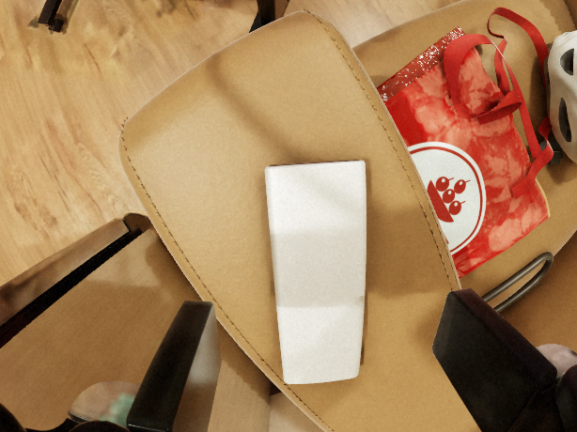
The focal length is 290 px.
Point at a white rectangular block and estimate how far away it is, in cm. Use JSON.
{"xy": [327, 269], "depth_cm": 9.5}
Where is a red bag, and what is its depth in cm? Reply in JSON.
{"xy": [471, 146], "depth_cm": 29.1}
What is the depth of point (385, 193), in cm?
10.1
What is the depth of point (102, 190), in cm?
80.6
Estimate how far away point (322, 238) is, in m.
0.093
